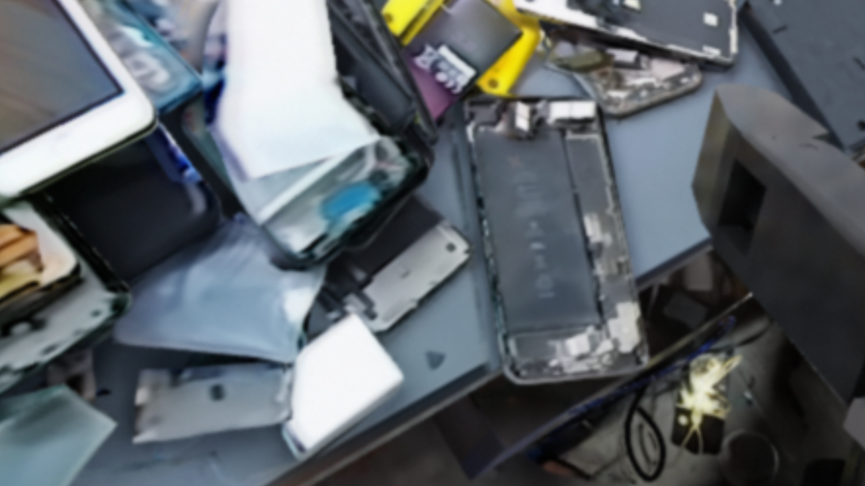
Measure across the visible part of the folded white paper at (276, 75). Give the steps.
Real span: about 6.2 cm
Edge pixels: (205, 101), (333, 55)
Span in the image = sqrt((333 - 205)^2 + (101 - 55)^2) = 136 px
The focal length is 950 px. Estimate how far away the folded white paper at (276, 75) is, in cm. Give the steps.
Depth = focal length * real span / span in the image = 950 * 6.2 / 136 = 43.3 cm
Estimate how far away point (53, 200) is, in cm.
40.9
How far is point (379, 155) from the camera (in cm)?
44.2
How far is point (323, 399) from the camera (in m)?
0.414
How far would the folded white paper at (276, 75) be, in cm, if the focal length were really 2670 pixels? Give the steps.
Depth = focal length * real span / span in the image = 2670 * 6.2 / 136 = 121.7 cm
